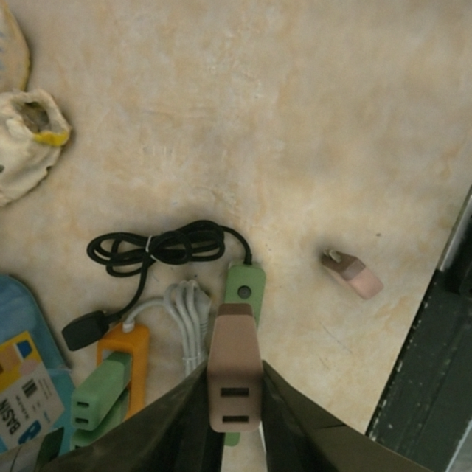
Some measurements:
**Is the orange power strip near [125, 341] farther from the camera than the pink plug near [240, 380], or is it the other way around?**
The orange power strip

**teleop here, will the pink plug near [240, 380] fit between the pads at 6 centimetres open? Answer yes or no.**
Yes

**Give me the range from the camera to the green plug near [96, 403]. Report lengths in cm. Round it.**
14 centimetres

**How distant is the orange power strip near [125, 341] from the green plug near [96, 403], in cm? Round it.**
5 centimetres

